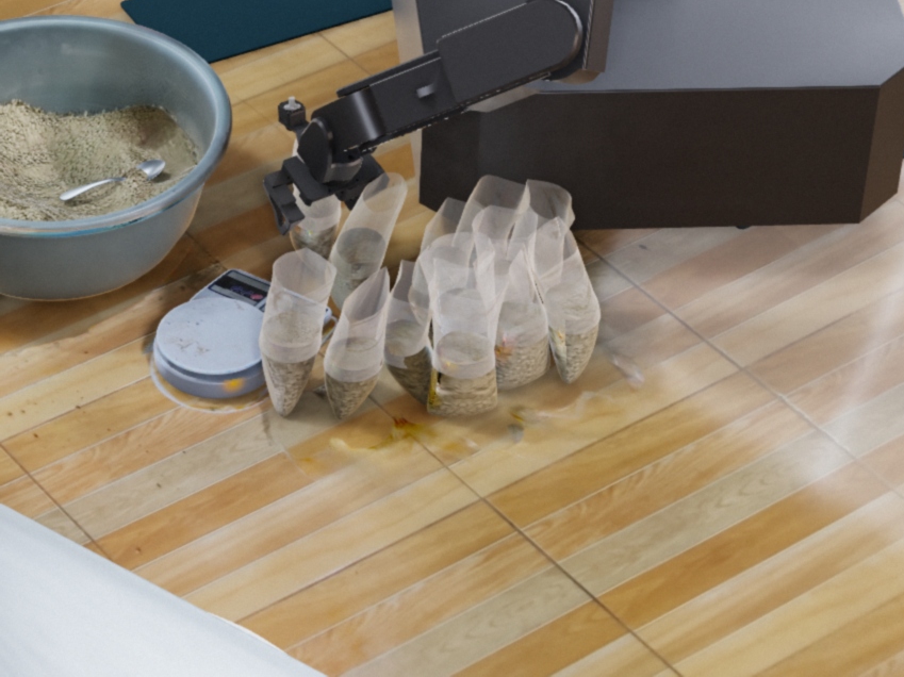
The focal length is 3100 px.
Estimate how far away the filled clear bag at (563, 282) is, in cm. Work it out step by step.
Actual span ≈ 17.8 cm
Opposite edges: (548, 221), (585, 367)
Apparent span = √((585 - 548)² + (367 - 221)²) = 151 px
Depth = focal length · actual span / apparent span = 3100 · 17.8 / 151 = 365.4 cm
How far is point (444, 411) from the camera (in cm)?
358.2
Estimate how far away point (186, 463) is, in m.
3.508
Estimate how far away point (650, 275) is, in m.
3.826
